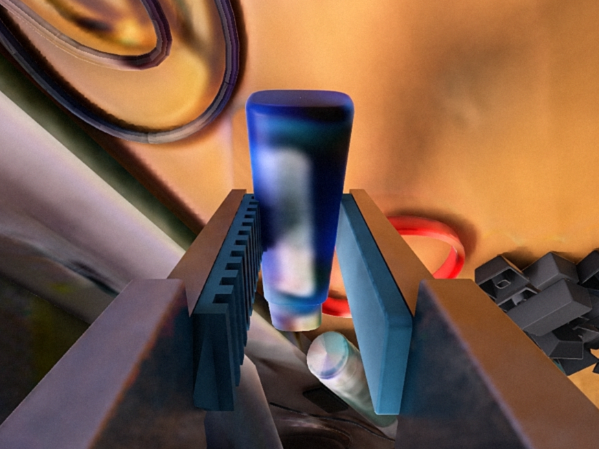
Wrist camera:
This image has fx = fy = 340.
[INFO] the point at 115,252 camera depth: 142 mm.
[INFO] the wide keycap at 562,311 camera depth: 158 mm.
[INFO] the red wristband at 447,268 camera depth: 160 mm.
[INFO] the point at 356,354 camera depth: 197 mm.
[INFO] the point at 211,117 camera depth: 110 mm.
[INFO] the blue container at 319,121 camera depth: 63 mm.
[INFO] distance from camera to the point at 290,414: 264 mm.
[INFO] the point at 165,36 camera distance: 90 mm.
